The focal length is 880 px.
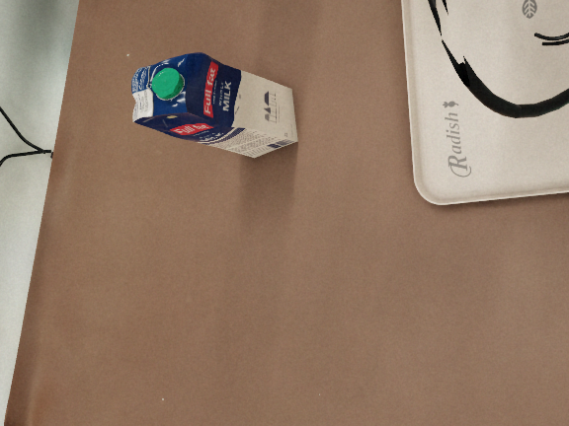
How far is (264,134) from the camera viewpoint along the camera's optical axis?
3.407 ft

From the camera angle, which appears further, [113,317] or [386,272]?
[113,317]

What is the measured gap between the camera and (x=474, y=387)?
0.928m

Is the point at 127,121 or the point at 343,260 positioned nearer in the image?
the point at 343,260

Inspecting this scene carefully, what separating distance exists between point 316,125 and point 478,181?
22.4 cm

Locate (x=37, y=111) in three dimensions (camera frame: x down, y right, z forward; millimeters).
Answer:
(-154, -377, 1355)

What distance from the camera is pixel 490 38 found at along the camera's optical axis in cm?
94.6

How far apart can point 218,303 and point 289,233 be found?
0.442 feet

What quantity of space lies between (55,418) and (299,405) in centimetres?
39.7

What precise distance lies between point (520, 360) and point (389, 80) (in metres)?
0.353

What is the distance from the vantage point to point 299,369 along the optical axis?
104.4cm

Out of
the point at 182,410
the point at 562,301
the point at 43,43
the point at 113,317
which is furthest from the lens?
the point at 43,43

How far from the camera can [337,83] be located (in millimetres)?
1062

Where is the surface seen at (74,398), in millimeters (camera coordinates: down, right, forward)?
(258, -291, 1230)

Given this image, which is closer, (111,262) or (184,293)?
(184,293)

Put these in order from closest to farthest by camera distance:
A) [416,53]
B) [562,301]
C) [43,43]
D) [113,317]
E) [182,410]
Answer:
[562,301], [416,53], [182,410], [113,317], [43,43]

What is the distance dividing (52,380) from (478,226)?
0.658 metres

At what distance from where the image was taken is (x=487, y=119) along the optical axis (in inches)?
37.19

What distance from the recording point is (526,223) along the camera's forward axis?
91.9 cm

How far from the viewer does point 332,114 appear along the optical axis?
3.480ft

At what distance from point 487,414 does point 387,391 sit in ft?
0.385

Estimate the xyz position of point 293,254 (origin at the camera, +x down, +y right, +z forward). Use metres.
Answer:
(0.051, 0.011, 1.067)

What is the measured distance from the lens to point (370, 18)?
1.048 metres
